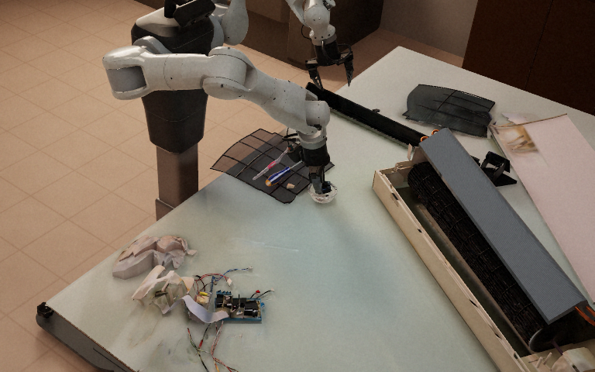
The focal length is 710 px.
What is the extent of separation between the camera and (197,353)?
1.676m

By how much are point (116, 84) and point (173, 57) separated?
181mm

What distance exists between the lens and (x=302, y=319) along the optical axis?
1.781 meters

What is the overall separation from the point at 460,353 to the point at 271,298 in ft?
1.611

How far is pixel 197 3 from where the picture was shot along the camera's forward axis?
1.893 metres

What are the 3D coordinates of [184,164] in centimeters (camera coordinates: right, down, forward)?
(-35.5, -6.7, 222.8)

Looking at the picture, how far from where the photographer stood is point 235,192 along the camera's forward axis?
2161 millimetres

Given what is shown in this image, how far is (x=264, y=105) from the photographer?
1840mm

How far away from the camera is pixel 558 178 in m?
2.310

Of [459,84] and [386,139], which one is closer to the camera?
[386,139]

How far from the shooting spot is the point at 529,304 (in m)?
1.706

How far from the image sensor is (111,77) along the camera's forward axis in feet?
6.018

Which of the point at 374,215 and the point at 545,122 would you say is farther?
the point at 545,122

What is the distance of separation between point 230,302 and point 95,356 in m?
0.995

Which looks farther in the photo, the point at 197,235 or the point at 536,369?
the point at 197,235

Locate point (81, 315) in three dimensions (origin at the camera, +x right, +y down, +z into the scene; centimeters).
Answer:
(-53.2, 31.8, 174.2)

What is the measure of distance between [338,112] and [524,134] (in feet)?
2.174
